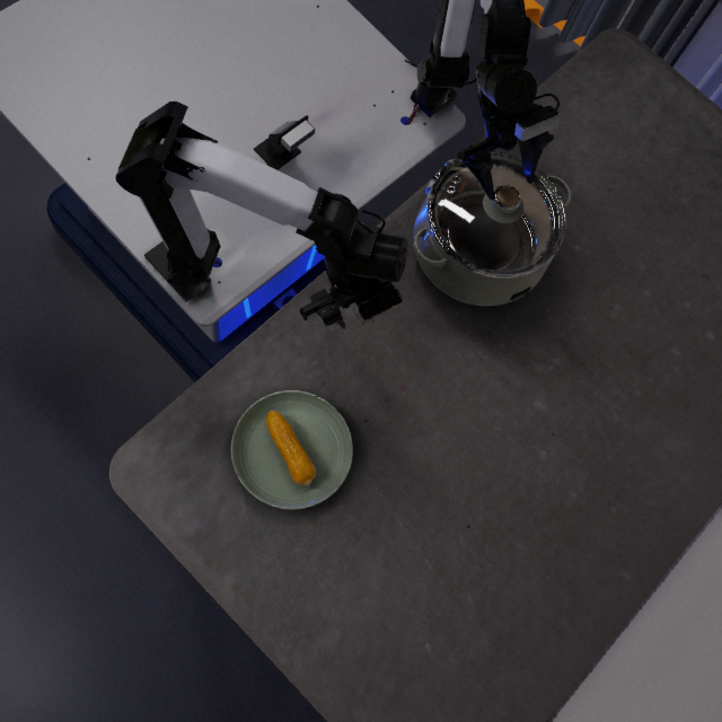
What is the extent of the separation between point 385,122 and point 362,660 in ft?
3.18

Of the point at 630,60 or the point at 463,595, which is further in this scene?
the point at 630,60

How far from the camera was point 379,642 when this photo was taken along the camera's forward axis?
1288 mm

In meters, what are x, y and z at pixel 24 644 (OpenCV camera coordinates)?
(-0.767, 0.646, 1.912)

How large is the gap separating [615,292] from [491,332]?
0.842ft

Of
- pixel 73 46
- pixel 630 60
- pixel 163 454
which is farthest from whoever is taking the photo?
pixel 630 60

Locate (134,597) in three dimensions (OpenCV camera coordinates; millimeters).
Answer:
(-532, 556, 1976)

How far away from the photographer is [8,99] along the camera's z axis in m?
1.50

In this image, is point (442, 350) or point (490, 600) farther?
point (442, 350)

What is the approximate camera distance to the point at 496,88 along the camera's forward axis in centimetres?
117.0

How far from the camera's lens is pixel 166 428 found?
136.0 centimetres

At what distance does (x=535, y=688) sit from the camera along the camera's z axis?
1.29 metres

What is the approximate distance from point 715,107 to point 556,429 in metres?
0.80

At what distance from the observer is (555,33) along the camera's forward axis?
2.72 meters

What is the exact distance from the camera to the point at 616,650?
4.269 feet

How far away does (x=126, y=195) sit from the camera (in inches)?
58.01

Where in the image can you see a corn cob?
(280, 438)

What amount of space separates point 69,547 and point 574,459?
123.0 cm
